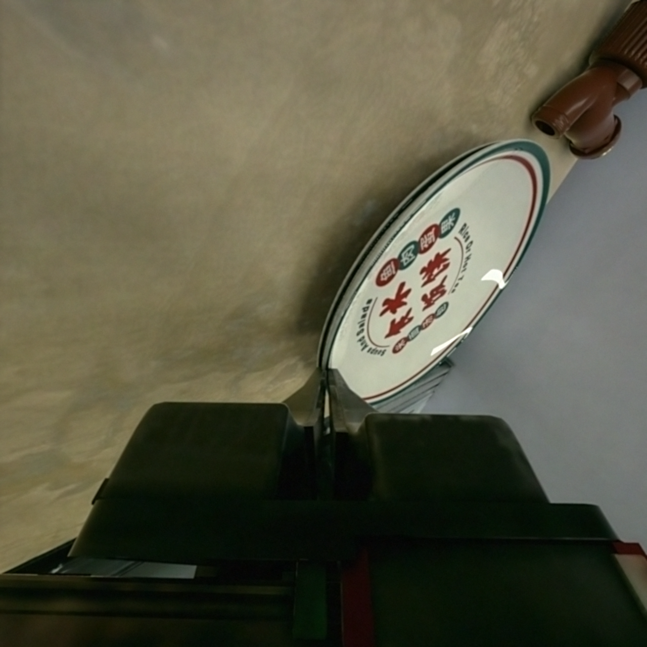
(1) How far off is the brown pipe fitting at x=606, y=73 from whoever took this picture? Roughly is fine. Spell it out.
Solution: six inches
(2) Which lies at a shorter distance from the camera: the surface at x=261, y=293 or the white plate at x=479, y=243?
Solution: the surface at x=261, y=293
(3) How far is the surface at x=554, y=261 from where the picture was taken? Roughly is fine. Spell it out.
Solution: twelve inches
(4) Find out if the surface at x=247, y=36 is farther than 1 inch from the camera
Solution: yes
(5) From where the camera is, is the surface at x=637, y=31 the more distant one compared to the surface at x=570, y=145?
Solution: no
